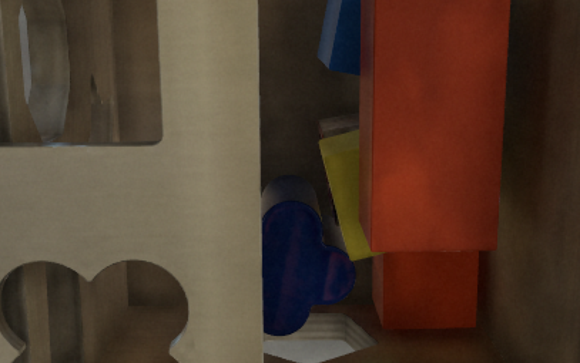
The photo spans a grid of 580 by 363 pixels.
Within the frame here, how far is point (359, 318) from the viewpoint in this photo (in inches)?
10.75

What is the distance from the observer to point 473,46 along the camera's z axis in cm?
18.0

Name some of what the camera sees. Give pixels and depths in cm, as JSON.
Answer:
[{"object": "red block", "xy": [405, 104], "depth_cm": 18.2}]

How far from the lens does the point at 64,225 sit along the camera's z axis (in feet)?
0.518

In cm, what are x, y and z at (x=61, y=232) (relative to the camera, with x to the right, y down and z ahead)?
(-4.4, 1.0, 15.8)

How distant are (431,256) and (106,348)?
0.104 m

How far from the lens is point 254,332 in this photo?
163 millimetres

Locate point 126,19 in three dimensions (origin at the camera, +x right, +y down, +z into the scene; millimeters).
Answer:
(-53, -52, 265)

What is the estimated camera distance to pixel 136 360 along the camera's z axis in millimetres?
239

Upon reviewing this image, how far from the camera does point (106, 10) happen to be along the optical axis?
25.4 cm

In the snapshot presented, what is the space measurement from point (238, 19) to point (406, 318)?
136 millimetres

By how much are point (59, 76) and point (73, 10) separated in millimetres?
18

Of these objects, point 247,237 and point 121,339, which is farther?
point 121,339

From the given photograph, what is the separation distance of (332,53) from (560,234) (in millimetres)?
71

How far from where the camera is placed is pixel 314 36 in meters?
0.267

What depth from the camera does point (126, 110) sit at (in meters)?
0.271

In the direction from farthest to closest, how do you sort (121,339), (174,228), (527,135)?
(121,339)
(527,135)
(174,228)

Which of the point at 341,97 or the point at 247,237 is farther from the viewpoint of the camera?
the point at 341,97
